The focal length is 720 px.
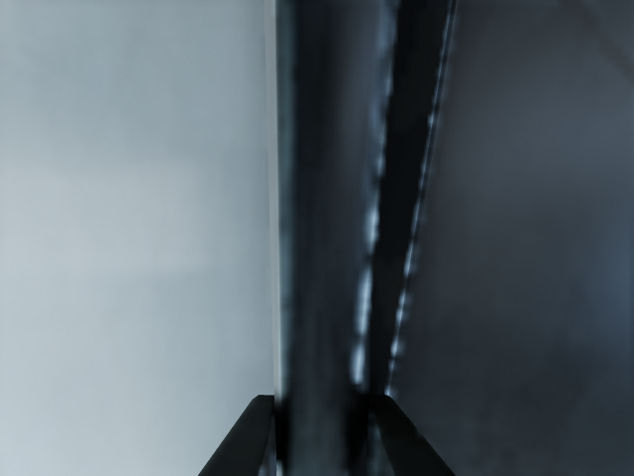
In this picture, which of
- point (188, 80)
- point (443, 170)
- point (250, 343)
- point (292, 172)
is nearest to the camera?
point (292, 172)

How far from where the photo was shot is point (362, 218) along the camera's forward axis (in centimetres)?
7.4

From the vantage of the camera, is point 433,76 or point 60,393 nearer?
point 433,76

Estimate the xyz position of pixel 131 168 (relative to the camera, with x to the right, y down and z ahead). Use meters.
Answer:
(-0.034, -0.013, 0.133)

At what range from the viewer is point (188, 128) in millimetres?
127

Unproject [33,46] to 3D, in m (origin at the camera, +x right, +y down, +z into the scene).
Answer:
(-0.046, -0.031, 0.116)

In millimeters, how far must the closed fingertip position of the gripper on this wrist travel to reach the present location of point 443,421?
29

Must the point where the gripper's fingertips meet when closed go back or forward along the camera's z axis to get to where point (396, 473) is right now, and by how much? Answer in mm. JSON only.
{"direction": "back", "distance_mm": 32}

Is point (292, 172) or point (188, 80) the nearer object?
point (292, 172)

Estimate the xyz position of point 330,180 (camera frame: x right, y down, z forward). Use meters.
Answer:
(0.001, -0.006, 0.070)

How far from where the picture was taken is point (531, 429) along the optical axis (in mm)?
134

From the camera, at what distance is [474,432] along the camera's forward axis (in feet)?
0.44

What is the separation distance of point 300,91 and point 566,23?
0.03 meters

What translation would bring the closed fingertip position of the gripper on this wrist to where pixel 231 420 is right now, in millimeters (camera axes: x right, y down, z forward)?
(-23, 19, 76)

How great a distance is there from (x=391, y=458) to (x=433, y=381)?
39 mm

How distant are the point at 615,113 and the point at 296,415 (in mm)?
56

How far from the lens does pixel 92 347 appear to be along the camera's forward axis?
0.17 m

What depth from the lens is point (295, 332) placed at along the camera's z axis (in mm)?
86

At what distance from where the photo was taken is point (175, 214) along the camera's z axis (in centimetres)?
14.1

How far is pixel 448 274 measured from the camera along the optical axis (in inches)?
4.15

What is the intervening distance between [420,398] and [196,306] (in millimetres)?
57

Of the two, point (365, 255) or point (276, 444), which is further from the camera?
point (276, 444)

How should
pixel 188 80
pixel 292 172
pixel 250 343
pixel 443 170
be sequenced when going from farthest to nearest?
pixel 250 343
pixel 188 80
pixel 443 170
pixel 292 172

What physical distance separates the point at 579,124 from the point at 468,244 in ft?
0.07

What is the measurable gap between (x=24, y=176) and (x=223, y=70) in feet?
0.15

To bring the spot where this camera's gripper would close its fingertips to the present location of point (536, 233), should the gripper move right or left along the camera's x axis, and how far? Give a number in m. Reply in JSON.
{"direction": "right", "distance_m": 0.030}

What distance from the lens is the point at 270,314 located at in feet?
0.53
